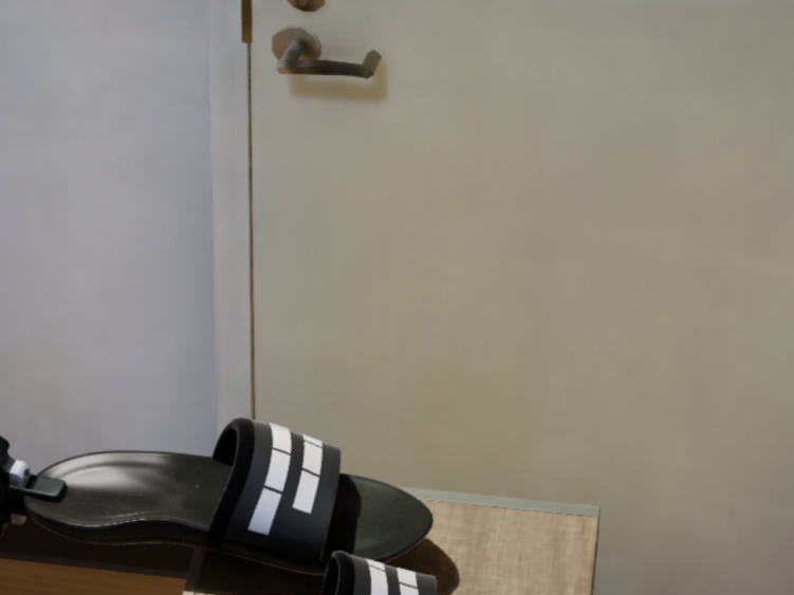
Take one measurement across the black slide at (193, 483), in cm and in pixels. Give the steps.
True span ≈ 28.5 cm
Endpoints: (52, 464), (432, 517)
Span in the image = √((432 - 52)² + (517 - 464)²) = 384 px
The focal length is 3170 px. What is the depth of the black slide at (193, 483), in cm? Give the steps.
Distance from the camera = focal length × true span / span in the image = 3170 × 28.5 / 384 = 235.3 cm
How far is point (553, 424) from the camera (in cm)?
427.5
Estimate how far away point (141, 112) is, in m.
4.064
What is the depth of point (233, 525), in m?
2.272
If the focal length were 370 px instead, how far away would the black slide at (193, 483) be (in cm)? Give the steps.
Distance from the camera = focal length × true span / span in the image = 370 × 28.5 / 384 = 27.5 cm
